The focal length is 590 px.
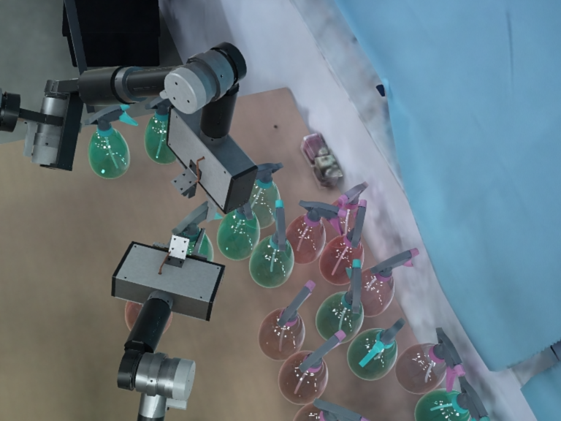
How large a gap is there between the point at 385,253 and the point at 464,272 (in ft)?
0.82

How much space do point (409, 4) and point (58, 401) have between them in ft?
3.11

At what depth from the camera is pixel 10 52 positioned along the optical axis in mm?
2410

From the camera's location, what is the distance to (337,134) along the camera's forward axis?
1.28 meters

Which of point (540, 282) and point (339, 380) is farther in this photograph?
point (339, 380)

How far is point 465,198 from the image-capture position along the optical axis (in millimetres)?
1005

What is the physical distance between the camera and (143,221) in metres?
1.23

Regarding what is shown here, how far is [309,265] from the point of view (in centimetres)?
123.1

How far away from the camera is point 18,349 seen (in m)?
1.06

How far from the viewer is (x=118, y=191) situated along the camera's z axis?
125.9 cm

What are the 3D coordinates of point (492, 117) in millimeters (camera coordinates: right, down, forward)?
(326, -143, 904)

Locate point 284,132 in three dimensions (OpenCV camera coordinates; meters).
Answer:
(0.010, -0.187, 1.410)

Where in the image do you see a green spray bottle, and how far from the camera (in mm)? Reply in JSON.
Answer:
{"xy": [106, 164], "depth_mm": 1211}

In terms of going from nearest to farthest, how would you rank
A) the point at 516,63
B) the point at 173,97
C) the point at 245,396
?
the point at 173,97 → the point at 516,63 → the point at 245,396

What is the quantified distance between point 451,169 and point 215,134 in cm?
46.3

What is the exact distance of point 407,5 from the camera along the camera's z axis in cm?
109.2

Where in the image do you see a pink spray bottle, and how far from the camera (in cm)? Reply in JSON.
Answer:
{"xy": [299, 232], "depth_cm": 114.2}

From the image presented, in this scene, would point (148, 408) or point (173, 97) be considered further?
point (148, 408)

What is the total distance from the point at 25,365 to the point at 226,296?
383 mm
